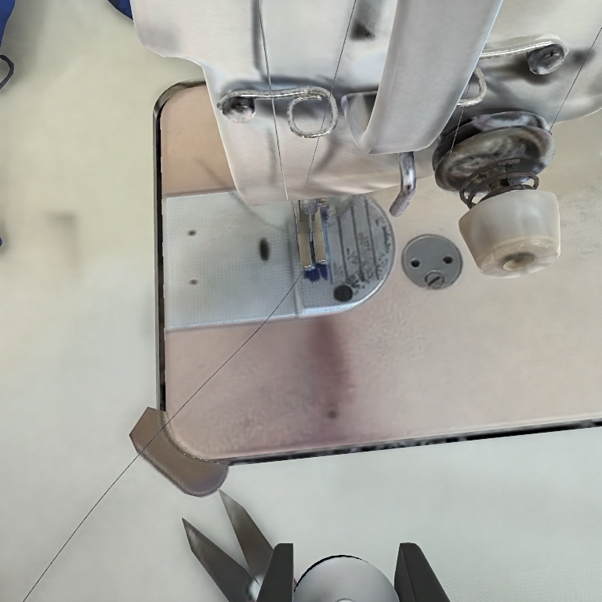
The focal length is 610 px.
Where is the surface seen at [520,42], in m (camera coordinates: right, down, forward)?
(0.038, -0.045, 0.106)

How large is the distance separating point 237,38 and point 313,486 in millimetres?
165

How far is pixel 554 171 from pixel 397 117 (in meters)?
0.22

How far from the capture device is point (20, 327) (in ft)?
0.81

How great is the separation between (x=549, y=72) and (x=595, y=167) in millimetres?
185

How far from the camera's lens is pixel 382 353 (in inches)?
9.48

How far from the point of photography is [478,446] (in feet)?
0.74

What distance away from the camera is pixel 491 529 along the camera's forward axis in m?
0.21

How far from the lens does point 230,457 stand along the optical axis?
228 mm

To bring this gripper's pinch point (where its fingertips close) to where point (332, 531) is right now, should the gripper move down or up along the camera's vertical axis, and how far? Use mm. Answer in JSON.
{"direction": "down", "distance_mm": 32}

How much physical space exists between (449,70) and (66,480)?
20.7cm

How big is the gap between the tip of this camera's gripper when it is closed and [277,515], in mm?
107

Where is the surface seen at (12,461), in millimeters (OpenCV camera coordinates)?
(-108, 60, 227)

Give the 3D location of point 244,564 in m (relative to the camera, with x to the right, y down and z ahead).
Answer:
(-0.020, 0.092, 0.212)

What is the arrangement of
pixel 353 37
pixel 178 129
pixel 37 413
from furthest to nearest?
1. pixel 178 129
2. pixel 37 413
3. pixel 353 37

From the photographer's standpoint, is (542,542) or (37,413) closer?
(542,542)

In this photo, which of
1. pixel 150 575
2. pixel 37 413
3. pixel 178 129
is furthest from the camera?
pixel 178 129

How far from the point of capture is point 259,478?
223mm

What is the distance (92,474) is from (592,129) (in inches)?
10.20

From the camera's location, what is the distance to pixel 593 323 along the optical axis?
0.24 meters

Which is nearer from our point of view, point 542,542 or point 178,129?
point 542,542

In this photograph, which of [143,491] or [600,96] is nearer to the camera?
[600,96]

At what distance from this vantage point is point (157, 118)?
291 mm

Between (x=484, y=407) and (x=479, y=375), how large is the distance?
13mm

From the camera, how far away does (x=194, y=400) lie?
0.24 m

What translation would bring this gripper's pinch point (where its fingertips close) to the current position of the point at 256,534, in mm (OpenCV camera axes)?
(-24, 33, 97)

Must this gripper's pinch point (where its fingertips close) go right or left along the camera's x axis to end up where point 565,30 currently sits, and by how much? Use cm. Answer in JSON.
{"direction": "right", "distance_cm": 3.7}
